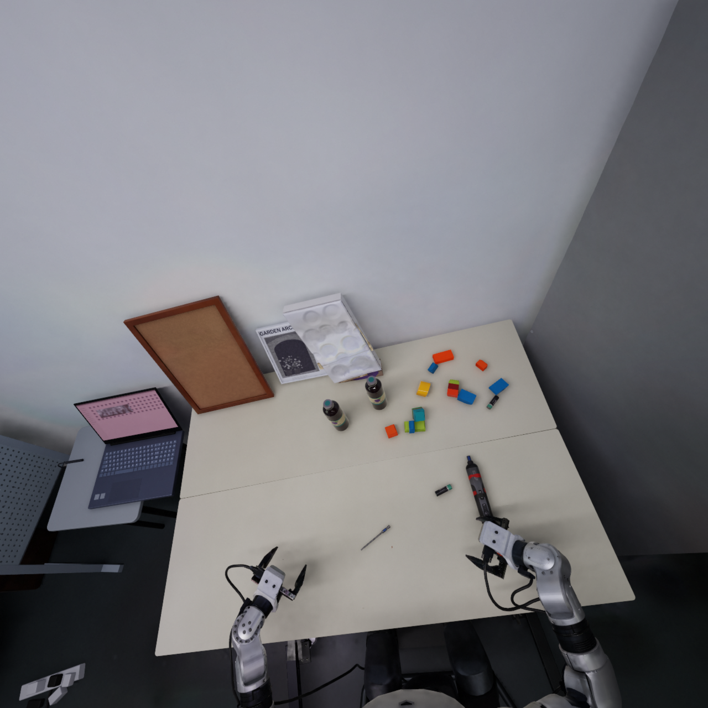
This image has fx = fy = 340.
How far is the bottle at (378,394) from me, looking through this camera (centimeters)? 103.2 centimeters
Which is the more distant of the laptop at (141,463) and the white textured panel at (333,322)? The laptop
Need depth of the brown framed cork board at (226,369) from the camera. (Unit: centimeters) 114.8 centimeters
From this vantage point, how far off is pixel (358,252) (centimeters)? 90.2 centimeters
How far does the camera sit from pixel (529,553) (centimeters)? 68.3 centimeters
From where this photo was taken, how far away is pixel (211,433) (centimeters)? 121.6 centimeters
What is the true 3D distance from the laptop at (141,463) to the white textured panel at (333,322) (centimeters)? 103.9 centimeters
